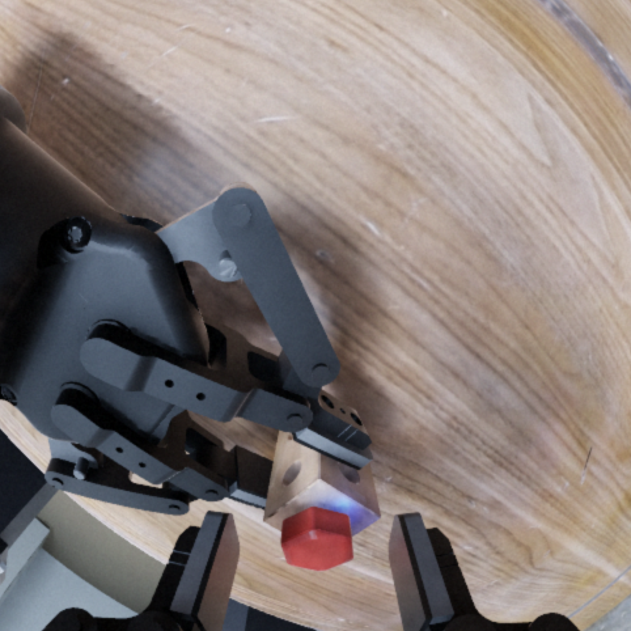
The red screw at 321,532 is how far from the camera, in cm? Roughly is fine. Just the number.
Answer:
9
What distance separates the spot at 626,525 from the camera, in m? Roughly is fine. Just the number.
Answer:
0.21
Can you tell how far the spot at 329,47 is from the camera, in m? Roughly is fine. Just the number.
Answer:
0.12
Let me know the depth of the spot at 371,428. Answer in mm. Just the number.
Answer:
163
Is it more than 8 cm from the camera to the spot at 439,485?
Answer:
Yes
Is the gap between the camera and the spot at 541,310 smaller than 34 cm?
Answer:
Yes
